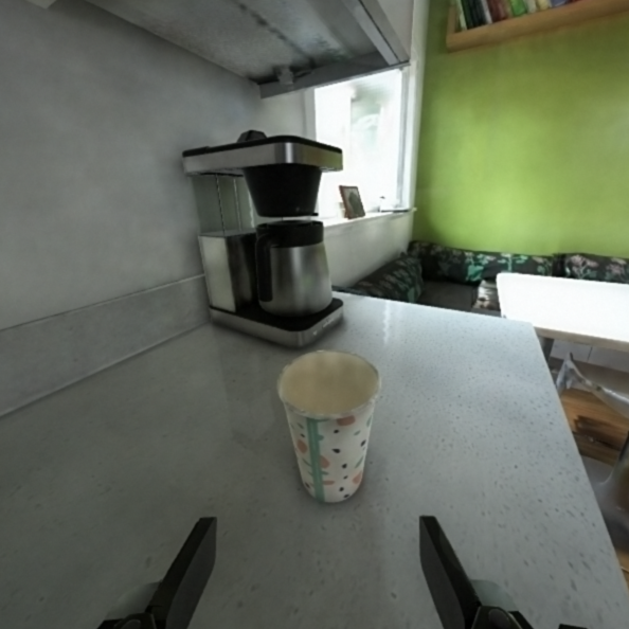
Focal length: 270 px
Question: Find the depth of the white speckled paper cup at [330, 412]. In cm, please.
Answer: 29.9 cm

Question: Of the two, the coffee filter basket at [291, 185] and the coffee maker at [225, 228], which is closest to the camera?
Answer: The coffee filter basket

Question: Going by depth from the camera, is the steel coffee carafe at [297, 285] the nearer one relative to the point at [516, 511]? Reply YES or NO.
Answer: NO

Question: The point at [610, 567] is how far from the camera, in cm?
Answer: 19.7 cm

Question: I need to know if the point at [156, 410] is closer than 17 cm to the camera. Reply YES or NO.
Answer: NO

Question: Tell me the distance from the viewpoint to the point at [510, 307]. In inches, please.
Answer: 39.4 in

